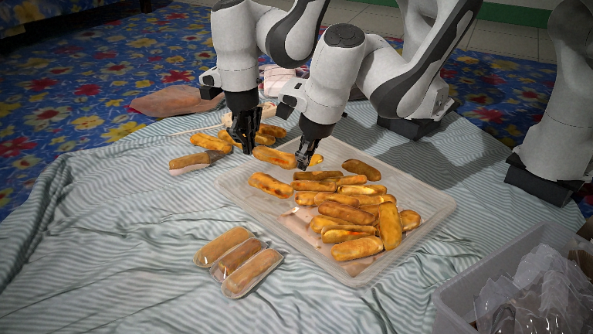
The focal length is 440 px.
viewer distance to the golden elongated snack near [277, 160]: 100.5 centimeters.
the brown translucent sheet near [179, 95] distance from viewpoint: 142.6 centimeters.
dist the translucent bag near [552, 285] to the golden elongated snack near [277, 160]: 58.3 centimeters.
the point at [322, 279] camera range: 83.4 centimeters.
the translucent bag near [552, 285] depth value: 73.1 centimeters.
farther from lens, the point at [408, 316] or the point at [520, 166]: The point at [520, 166].
the point at [505, 39] distance to camera: 211.7 centimeters.
